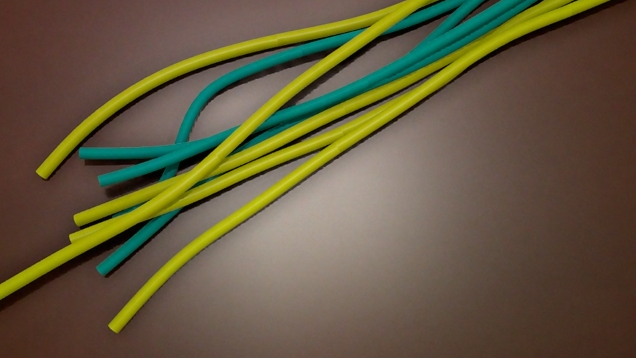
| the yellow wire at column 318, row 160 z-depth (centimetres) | 13 |
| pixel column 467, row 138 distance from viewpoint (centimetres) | 14 |
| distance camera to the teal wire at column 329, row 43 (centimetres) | 13 |
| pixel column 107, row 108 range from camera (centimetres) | 13 |
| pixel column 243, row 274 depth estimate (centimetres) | 13 |
